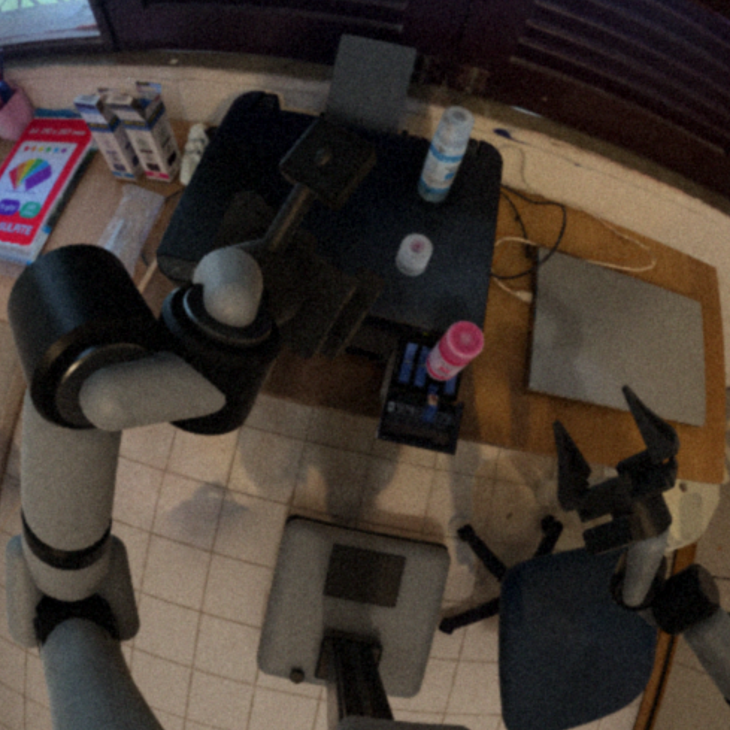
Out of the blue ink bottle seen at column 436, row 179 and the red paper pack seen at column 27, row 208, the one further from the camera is the red paper pack.
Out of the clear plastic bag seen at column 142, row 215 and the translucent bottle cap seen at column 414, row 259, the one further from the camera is the clear plastic bag.
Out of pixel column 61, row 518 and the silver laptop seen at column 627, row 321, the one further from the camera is the silver laptop seen at column 627, row 321.
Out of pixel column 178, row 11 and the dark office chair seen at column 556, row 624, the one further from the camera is the dark office chair seen at column 556, row 624.
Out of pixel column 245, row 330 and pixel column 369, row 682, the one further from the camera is pixel column 369, row 682.
